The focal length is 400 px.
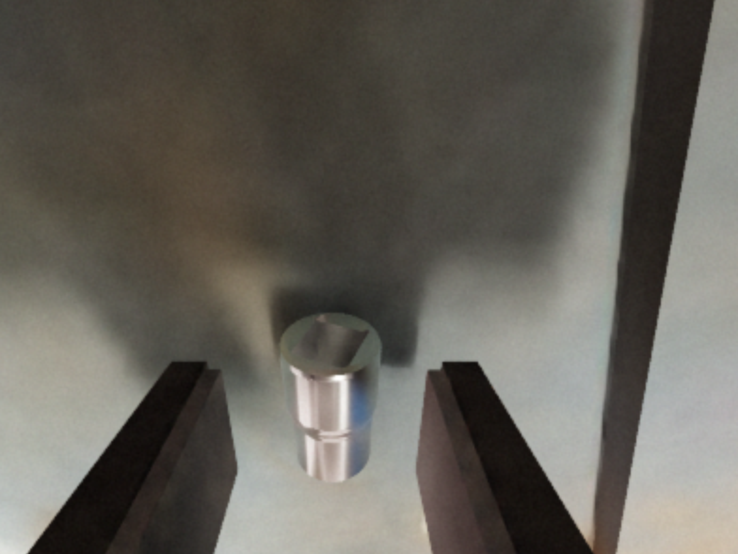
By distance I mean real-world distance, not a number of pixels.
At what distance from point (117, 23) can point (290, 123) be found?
0.101 feet

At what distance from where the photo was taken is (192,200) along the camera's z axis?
0.08 meters

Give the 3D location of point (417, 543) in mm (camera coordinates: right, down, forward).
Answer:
(18, 104, 147)

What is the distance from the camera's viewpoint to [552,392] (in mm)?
111

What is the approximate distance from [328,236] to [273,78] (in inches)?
1.19

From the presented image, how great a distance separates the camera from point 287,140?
0.08 meters

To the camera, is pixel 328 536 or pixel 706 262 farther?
pixel 328 536

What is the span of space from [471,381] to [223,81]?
6.7 centimetres

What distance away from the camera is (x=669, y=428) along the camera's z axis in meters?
0.10

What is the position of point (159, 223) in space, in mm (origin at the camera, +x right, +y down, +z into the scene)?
(-44, -11, 82)

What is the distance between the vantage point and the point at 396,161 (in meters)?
0.08

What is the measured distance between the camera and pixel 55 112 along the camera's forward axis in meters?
0.07

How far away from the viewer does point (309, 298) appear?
0.09 meters

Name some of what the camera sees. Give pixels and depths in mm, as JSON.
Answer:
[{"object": "silver socket", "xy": [337, 404], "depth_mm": 78}]

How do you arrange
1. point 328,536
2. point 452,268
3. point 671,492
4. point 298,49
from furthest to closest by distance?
point 328,536 > point 671,492 > point 452,268 > point 298,49

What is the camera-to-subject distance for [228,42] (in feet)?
0.22

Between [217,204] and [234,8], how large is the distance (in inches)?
1.29

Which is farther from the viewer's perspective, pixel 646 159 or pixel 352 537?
pixel 352 537
